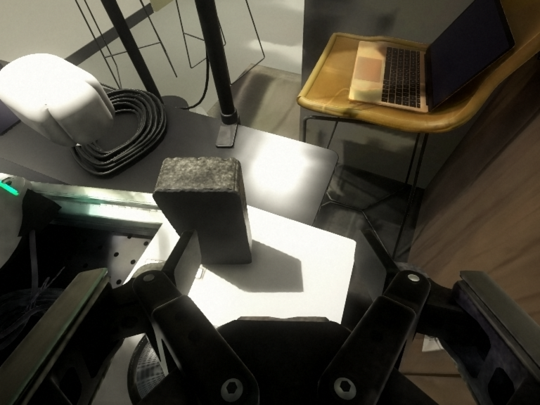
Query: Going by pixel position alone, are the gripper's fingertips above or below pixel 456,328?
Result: above
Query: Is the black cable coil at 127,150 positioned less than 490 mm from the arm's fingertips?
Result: yes
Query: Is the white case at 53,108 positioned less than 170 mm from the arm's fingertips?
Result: no
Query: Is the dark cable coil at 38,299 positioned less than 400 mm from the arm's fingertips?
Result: yes
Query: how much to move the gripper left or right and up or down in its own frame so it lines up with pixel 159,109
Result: left by 205 mm and up by 44 mm
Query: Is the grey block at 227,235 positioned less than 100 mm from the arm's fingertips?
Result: yes
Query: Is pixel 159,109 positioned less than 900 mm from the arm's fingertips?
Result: yes
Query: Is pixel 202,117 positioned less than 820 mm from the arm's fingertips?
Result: yes
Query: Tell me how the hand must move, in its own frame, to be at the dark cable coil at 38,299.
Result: left by 237 mm, down by 116 mm and forward by 68 mm
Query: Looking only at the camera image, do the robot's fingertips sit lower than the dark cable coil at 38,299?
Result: no
